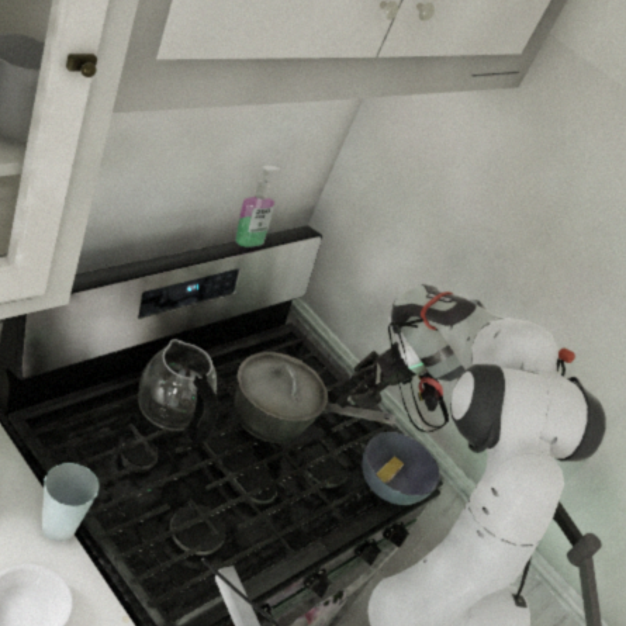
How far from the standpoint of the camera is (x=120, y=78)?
103.1 centimetres

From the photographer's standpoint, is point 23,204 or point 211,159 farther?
point 211,159

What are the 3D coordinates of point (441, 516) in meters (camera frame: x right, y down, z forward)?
(0.305, 0.485, 2.037)

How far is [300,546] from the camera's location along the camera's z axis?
5.473ft

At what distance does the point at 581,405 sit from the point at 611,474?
1.940 feet

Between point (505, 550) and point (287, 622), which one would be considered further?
point (287, 622)

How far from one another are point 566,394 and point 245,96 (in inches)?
23.43

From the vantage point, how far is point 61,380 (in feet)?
5.542

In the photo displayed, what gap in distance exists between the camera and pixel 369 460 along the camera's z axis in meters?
1.843

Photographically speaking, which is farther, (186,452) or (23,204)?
(186,452)

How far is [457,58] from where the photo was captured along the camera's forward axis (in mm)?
1465

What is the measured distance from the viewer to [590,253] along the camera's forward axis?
1.627 m

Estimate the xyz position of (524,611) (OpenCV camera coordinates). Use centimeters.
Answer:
(31.3, 44.1, 125.9)

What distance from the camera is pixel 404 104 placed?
1869mm

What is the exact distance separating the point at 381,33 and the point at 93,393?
2.940 feet

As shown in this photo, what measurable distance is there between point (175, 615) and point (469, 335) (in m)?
0.689

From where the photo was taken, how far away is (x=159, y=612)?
141.9 centimetres
